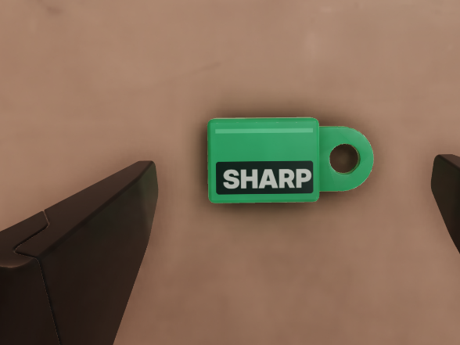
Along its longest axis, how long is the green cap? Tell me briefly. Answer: The maximum extent of the green cap is roughly 5.0 centimeters.
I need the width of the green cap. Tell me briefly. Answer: From the image, the width of the green cap is estimated at 2.6 centimeters.
